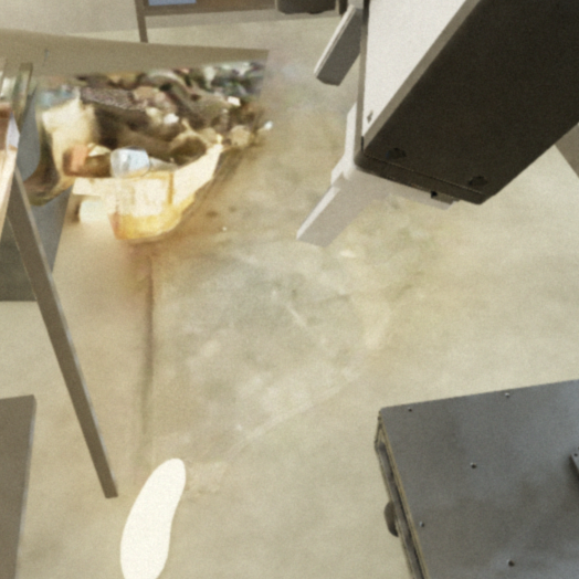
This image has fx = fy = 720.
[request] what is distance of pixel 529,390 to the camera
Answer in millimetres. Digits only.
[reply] 1455
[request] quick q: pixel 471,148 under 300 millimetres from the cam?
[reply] Yes
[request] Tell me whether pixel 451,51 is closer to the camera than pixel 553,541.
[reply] Yes
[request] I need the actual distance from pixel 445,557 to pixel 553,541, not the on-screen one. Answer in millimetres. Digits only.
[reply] 194
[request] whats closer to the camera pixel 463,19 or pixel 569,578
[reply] pixel 463,19
